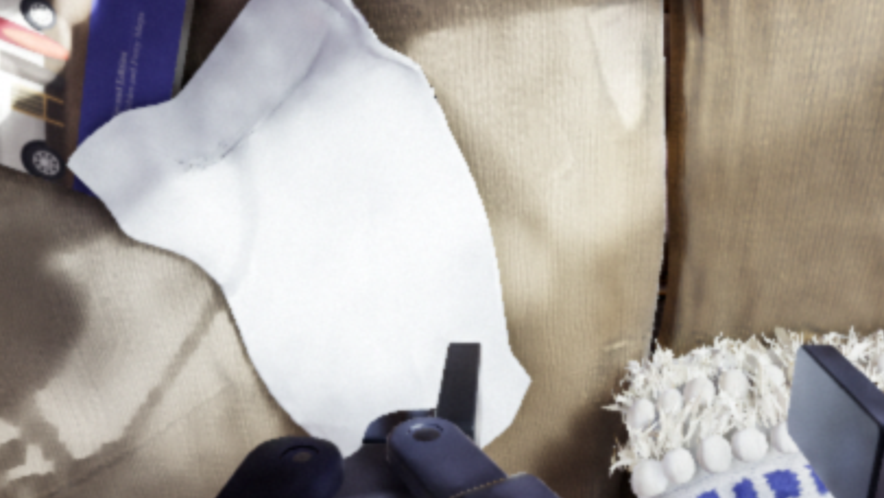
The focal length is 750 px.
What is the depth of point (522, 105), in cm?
43.8
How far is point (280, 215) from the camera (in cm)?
47.7
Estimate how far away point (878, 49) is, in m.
0.418
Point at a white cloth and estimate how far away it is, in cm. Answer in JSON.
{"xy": [267, 195], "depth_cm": 47.1}
